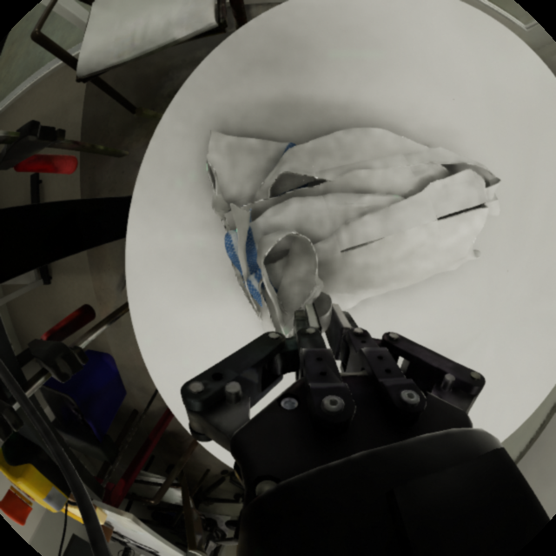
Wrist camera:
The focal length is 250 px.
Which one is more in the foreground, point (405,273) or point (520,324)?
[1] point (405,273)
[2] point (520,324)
[1] point (405,273)
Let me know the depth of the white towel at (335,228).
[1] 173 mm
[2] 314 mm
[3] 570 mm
[1] 173 mm
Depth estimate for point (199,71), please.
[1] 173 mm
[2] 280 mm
[1] 173 mm
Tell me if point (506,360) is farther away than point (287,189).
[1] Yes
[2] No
[1] Yes
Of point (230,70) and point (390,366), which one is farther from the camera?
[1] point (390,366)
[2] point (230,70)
[2] point (230,70)
